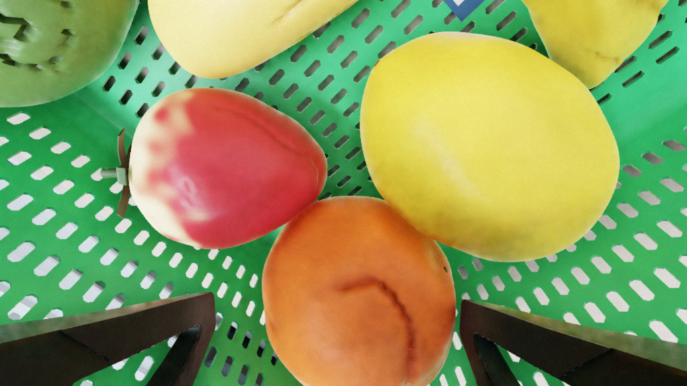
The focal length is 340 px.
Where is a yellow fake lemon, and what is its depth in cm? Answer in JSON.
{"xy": [438, 112], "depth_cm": 7.9}
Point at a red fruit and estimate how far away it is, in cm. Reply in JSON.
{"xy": [272, 167], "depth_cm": 9.8}
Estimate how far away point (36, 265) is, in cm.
9.9
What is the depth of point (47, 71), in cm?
8.5
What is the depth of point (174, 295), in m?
0.123
